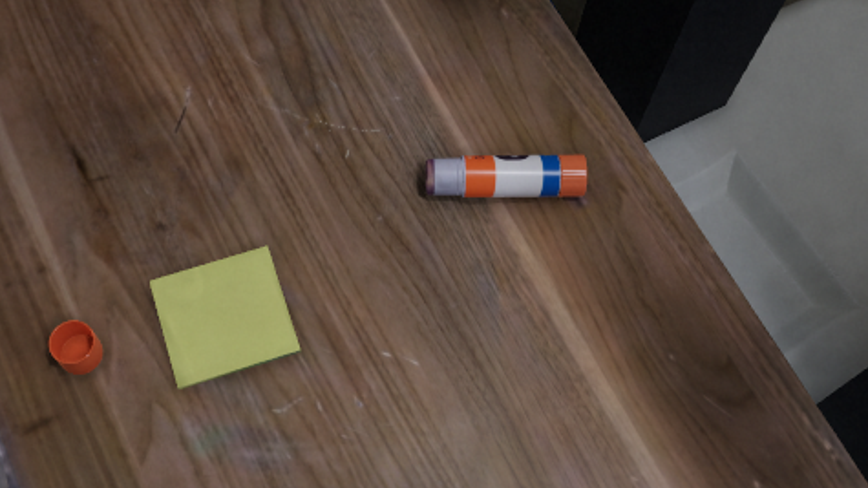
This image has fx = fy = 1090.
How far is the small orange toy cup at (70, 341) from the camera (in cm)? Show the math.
Physical size ~ 3.4 cm
Edge pixels: (56, 327), (96, 367)
Apparent size = sqrt((96 - 56)**2 + (367 - 327)**2) = 57 px
Distance = focal length * physical size / apparent size = 1090 * 3.4 / 57 = 65.0 cm
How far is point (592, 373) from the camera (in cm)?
68.2
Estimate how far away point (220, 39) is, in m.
0.781
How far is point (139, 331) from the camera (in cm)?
69.3
